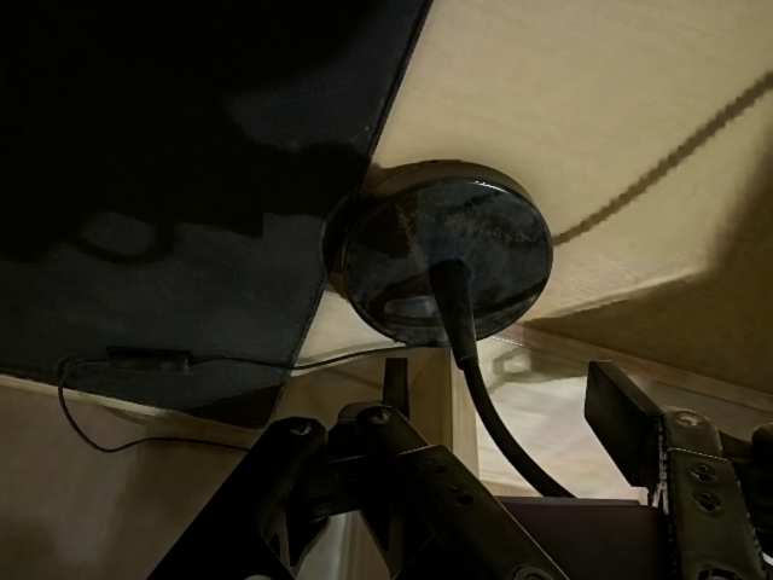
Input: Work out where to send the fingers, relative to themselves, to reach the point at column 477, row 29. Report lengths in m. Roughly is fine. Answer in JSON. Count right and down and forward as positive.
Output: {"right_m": 0.00, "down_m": -0.13, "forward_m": 0.08}
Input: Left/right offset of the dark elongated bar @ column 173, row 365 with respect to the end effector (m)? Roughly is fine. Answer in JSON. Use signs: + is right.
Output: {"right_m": -0.20}
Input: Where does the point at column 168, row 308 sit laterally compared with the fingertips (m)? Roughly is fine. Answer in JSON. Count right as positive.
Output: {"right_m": -0.19}
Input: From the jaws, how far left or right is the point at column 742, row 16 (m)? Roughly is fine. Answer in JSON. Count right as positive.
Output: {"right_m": 0.11}
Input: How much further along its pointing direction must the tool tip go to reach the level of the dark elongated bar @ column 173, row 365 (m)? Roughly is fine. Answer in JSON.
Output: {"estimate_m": 0.18}
